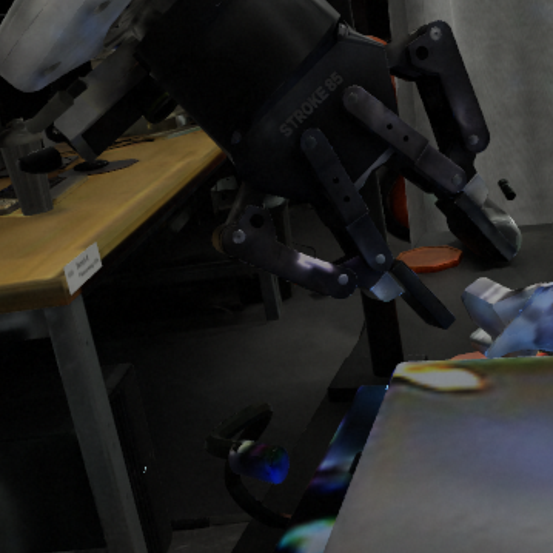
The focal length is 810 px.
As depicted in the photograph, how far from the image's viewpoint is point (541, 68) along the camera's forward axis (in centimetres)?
107.7

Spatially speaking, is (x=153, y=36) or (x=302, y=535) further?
(x=153, y=36)

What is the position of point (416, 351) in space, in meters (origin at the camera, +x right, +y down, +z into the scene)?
(0.103, 0.055, 0.597)

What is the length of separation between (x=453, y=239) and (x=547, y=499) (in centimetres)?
70.4

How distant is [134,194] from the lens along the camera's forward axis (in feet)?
6.447

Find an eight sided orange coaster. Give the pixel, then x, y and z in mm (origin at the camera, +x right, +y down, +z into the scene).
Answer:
(419, 256), at (141, -20, 794)

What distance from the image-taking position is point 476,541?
0.523ft

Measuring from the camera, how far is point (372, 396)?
33.5 centimetres

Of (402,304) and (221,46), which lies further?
(402,304)

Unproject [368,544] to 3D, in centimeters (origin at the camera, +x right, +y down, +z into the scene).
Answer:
(1.9, 5.4, 16.5)

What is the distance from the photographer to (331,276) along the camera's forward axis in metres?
0.336

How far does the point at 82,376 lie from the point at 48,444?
215 millimetres

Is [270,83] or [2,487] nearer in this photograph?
[270,83]

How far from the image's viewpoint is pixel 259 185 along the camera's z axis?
1.085ft

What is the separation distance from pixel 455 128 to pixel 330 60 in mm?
63

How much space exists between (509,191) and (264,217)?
1.549 ft

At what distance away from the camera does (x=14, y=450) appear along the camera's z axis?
4.986ft

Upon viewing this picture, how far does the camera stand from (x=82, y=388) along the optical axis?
1378 millimetres
